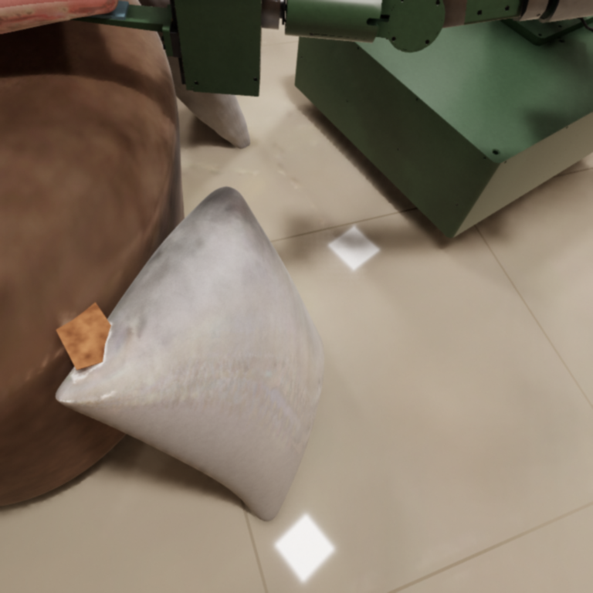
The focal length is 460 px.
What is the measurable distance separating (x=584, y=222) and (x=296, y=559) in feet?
2.879

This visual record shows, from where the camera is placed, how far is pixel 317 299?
83.2 centimetres

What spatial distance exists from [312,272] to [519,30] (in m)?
0.602

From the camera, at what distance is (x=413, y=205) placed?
963 mm

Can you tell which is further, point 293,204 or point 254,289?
point 293,204

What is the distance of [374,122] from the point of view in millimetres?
872

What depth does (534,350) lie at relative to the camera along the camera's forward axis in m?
0.821

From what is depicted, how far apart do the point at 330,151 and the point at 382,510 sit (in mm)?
724

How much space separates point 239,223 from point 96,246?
13.3 cm

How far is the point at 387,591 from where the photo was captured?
0.620 meters

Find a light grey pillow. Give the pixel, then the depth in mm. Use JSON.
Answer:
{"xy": [218, 292], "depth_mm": 395}

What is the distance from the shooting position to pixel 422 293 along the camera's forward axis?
2.815 feet

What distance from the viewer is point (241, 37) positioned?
0.398 metres

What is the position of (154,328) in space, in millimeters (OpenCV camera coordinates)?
(-112, 25, 363)

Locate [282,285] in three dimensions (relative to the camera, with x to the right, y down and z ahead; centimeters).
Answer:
(-1.5, -1.2, 47.9)

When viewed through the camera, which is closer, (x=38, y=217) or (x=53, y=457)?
(x=38, y=217)

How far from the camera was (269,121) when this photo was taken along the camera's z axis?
3.443ft

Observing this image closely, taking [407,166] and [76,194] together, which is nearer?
[76,194]
